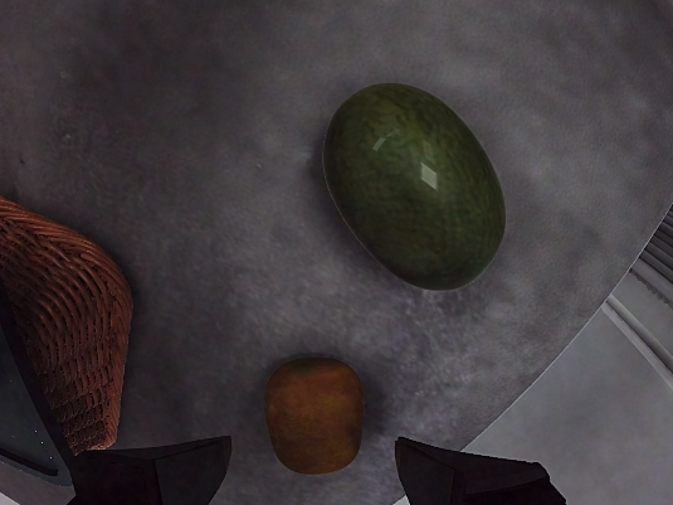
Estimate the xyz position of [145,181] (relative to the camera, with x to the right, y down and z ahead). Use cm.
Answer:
(-9.1, -3.3, 17.2)

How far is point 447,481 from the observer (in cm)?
10.7

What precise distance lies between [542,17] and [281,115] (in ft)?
0.418

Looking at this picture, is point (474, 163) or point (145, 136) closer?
point (474, 163)

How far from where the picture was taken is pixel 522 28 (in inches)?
5.65

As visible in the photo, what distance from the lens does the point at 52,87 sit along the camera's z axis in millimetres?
149

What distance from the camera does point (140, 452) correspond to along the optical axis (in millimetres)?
110

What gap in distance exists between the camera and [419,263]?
13.4 cm

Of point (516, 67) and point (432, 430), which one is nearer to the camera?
point (516, 67)

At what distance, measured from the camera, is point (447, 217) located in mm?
123

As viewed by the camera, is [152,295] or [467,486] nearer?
[467,486]

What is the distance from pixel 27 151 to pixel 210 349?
0.496 ft

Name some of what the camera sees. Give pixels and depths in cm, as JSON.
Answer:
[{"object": "brown fruit", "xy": [320, 441], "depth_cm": 18.4}, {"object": "green fruit", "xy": [394, 175], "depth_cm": 12.1}]

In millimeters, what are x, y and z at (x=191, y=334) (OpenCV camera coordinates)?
(-81, 46, 210)

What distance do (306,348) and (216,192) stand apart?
9.6cm

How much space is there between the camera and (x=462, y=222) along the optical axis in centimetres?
12.3

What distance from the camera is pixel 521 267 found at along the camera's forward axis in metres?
0.195

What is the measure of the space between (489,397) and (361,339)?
102 mm
